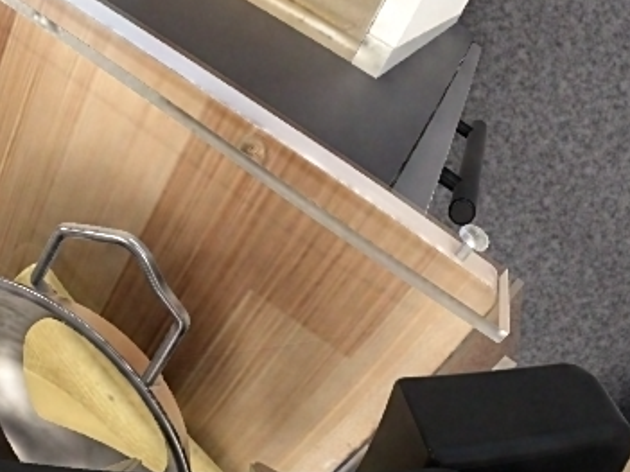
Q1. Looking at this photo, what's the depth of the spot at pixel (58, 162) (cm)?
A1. 15.6 centimeters

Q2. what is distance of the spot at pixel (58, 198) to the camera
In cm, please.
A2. 16.1 centimeters

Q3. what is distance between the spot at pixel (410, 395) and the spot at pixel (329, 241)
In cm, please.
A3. 9.1 centimeters

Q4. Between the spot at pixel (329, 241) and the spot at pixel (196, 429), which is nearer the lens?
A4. The spot at pixel (329, 241)

